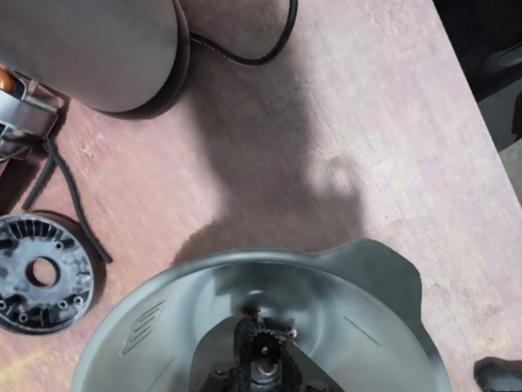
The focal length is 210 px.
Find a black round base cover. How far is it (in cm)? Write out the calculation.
Pixel: (36, 304)
Edges: (33, 212), (33, 337)
Size in pixels = 337 - 212 = 125 px
Physical size ~ 10.7 cm
Distance = focal length * physical size / size in pixels = 210 * 10.7 / 125 = 18.0 cm
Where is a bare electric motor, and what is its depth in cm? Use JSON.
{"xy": [25, 112], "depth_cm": 14.7}
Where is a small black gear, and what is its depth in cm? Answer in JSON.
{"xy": [275, 346], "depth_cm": 13.1}
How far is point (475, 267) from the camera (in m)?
0.190
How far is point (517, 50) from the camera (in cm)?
32.3
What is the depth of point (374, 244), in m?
0.088
